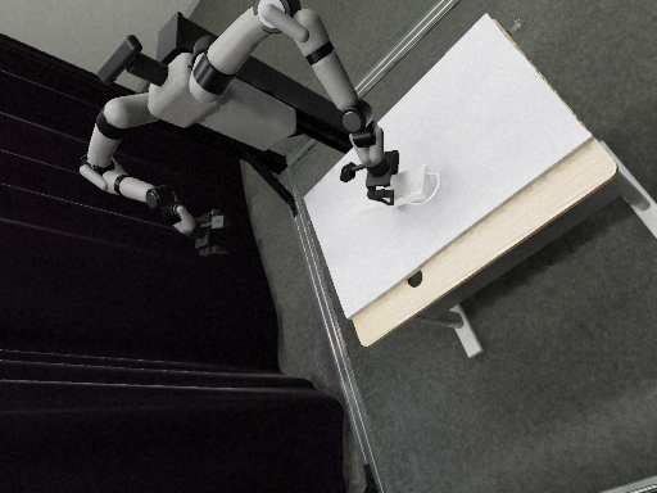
**Question:** Tell me the distance from the viewpoint to the point at (289, 13). Reply in plain English.
**Answer:** It's roughly 1.07m from the lens.

**Question:** So how far is the point at (656, 349) from the point at (294, 347)? Reply in plain English.
**Answer:** It comes to 1.60m.

**Question:** Please tell me the depth of the point at (294, 347) as seen from the camera. Reply in plain English.
**Answer:** The depth is 2.61m.

**Question:** At what distance from the camera does the point at (415, 73) appear? Reply in plain English.
**Answer:** I'd say 2.42m.

**Question:** Judge whether the point at (409, 44) lies more than 1m away from the camera. Yes or no?
**Answer:** Yes

**Question:** Any idea how far the point at (161, 360) is from the point at (409, 44)? Reply in plain English.
**Answer:** It comes to 1.83m.

**Question:** The point at (289, 13) from the point at (291, 163), distance? Reply in plain English.
**Answer:** 1.86m or so.

**Question:** Say which is nearer to the lens: the point at (161, 360) or the point at (291, 163). Reply in plain English.
**Answer:** That's the point at (161, 360).

